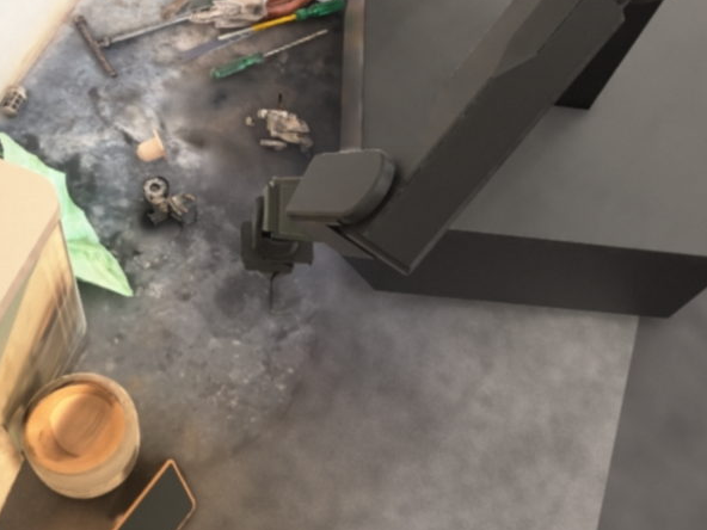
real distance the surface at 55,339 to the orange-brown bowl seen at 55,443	0.14m
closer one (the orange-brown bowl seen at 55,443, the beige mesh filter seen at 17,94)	the orange-brown bowl
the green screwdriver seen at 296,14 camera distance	1.59m
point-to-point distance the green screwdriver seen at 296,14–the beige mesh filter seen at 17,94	0.51m
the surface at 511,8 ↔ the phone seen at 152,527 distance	0.79m
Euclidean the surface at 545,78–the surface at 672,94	0.61m
